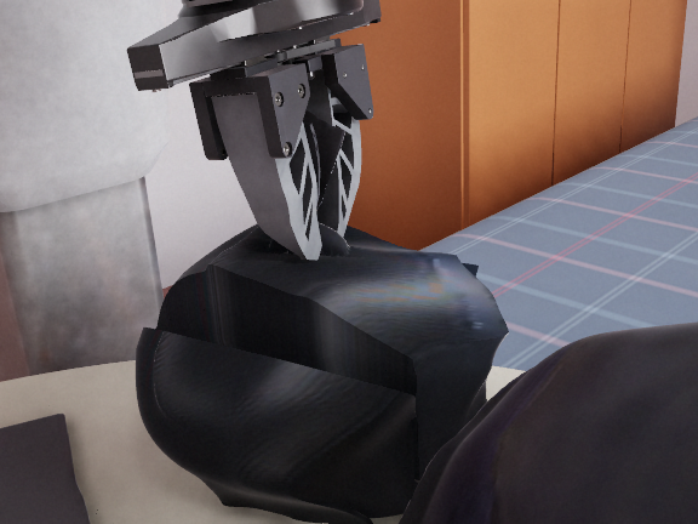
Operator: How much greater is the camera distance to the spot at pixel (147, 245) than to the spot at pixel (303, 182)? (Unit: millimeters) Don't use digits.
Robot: two hundred fourteen millimetres
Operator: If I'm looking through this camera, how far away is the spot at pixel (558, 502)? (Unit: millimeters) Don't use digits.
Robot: two hundred seventeen millimetres
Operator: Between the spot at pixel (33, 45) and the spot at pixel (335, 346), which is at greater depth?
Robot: the spot at pixel (33, 45)
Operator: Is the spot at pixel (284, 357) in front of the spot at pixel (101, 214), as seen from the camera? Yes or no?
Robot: yes
